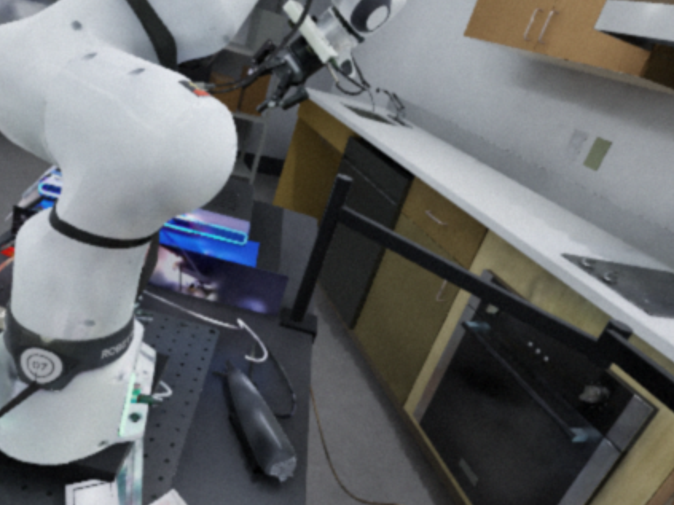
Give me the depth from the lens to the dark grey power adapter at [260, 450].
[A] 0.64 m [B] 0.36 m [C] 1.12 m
[A]

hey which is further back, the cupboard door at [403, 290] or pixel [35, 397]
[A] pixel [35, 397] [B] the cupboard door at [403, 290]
[B]

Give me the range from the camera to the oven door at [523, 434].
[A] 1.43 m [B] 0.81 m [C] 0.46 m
[A]

